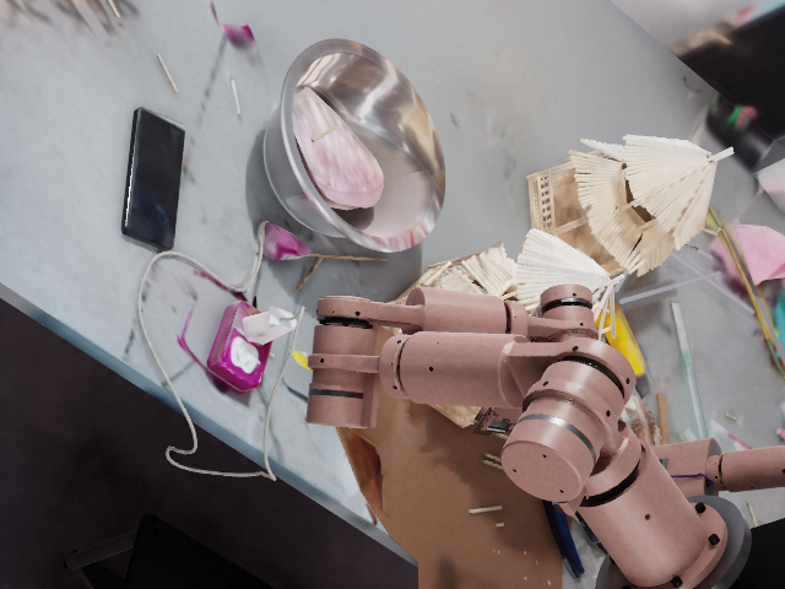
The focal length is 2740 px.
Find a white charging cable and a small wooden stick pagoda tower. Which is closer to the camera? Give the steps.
White charging cable: pixel (302, 358), depth ≈ 311.4 cm
Small wooden stick pagoda tower: pixel (651, 182), depth ≈ 353.1 cm
Compare the depths: 311.4 < 353.1
Closer to the camera: white charging cable
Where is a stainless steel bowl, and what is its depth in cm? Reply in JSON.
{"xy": [383, 103], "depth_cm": 340.1}
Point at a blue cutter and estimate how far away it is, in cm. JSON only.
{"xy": [575, 566], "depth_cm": 347.8}
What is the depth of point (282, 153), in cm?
325.5
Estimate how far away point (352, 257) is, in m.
3.371
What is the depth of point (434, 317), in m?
2.829
